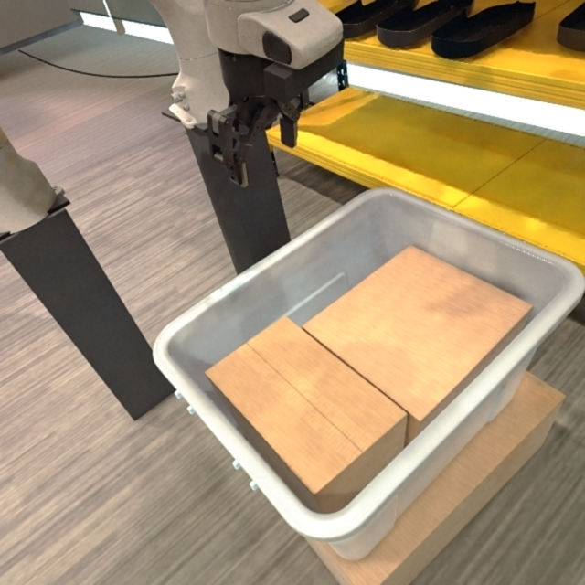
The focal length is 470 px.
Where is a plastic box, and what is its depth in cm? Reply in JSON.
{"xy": [362, 249], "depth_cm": 101.5}
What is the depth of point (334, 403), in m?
0.71
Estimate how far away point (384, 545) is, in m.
0.79
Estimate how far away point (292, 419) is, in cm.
70.2
